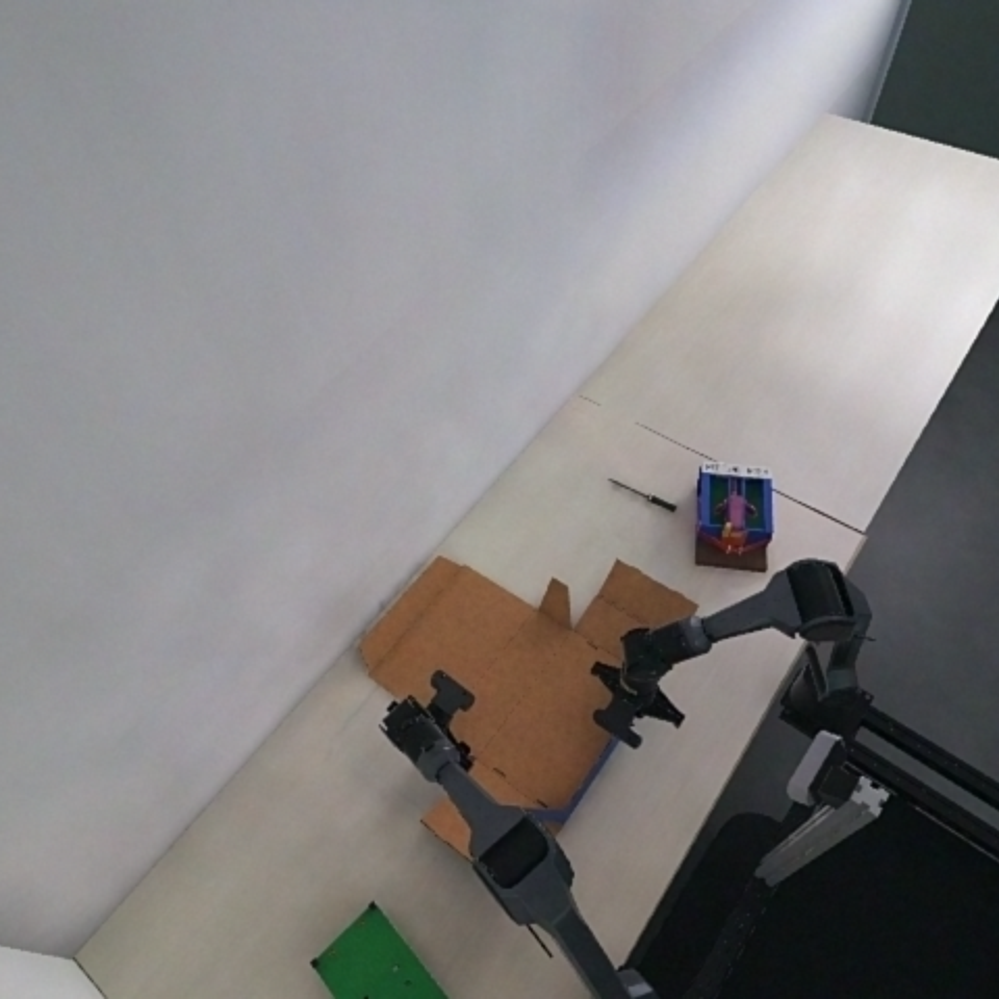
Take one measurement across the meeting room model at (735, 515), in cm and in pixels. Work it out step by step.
Real span ≈ 21.6 cm
Edges: (732, 568), (738, 464)
Span in the image = √((738 − 732)² + (568 − 464)²) = 104 px
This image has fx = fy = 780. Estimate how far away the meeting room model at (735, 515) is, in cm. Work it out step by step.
Distance from the camera = focal length × real span / span in the image = 780 × 21.6 / 104 = 162.0 cm
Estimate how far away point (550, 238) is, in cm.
139.7
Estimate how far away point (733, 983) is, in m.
1.157
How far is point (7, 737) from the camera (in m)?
0.902
